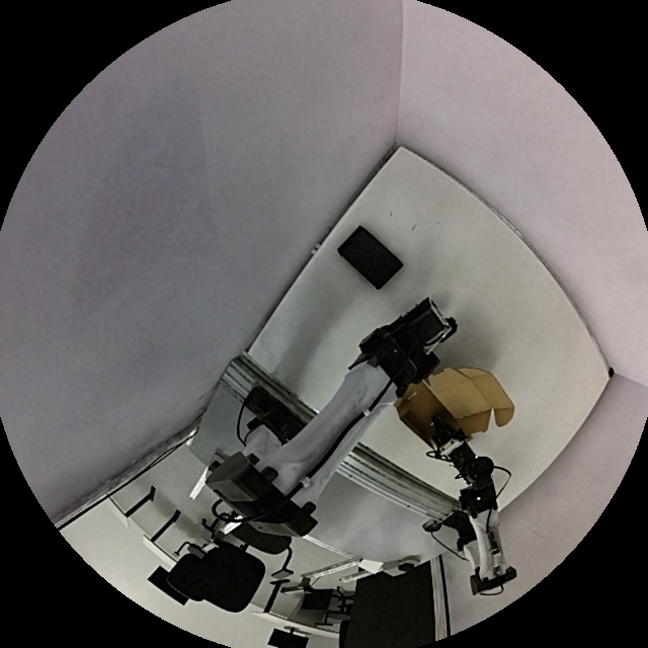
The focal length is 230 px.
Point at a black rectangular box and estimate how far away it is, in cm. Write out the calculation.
Location: (378, 270)
Opposite edges: (355, 271), (382, 244)
Apparent size = √((382 − 355)² + (271 − 244)²) = 38 px
Real size ≈ 8.5 cm
Depth = focal length × real size / apparent size = 230 × 8.5 / 38 = 51.4 cm
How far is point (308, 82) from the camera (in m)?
0.16
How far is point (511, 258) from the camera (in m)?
0.44
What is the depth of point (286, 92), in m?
0.15
